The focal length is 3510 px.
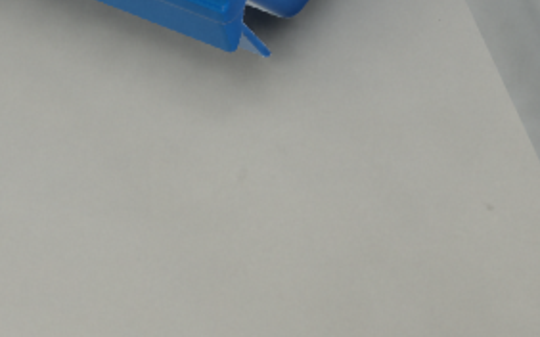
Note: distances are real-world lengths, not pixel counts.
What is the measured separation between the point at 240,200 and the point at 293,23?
5.8 cm

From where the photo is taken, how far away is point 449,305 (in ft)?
2.755

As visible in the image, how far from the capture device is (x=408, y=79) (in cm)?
88.7

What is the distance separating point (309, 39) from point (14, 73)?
0.079m

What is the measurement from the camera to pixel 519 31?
1.859ft

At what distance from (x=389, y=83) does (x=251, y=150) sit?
0.039 metres

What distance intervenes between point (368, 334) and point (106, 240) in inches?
3.05

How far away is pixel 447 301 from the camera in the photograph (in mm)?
840

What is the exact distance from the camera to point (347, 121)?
0.883m

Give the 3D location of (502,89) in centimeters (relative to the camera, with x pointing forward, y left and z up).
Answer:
(87.8, -5.8, 2.0)

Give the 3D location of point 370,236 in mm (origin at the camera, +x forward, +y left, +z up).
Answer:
(858, -25, -17)

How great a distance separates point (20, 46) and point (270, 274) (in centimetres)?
11.1

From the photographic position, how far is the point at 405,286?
2.776ft

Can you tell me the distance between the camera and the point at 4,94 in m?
0.916

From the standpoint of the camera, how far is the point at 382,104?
884mm

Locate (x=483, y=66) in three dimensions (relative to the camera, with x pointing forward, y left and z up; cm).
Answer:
(88.4, -5.4, 2.6)

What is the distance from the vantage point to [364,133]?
0.879m
